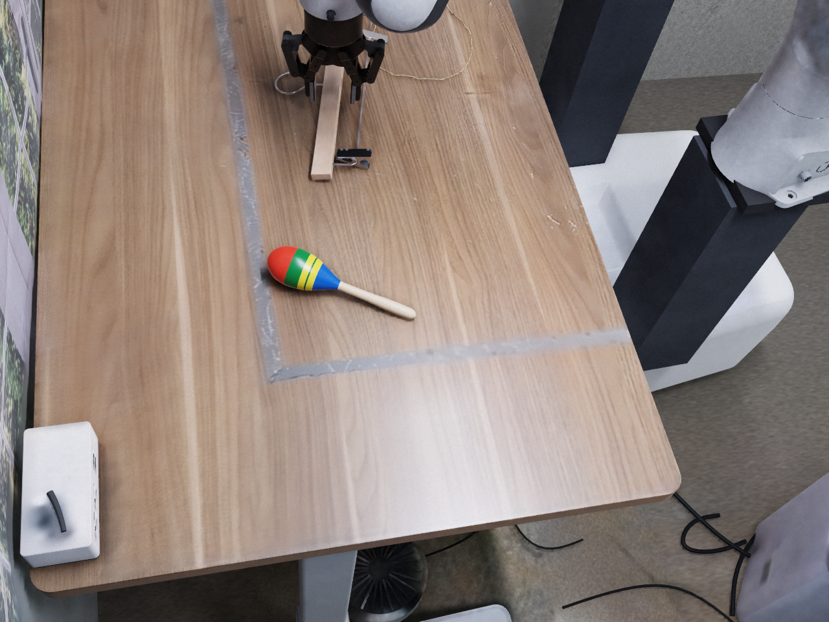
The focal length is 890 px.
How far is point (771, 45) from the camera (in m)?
2.62
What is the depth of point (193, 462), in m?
0.99
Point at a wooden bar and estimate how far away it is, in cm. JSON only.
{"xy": [323, 159], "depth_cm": 122.0}
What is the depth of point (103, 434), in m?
1.00
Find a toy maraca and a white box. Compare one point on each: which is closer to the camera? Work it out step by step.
Toy maraca: at (309, 269), depth ≈ 109.2 cm
White box: at (67, 469), depth ≈ 92.8 cm
Depths: 92.8 < 109.2
Closer: white box
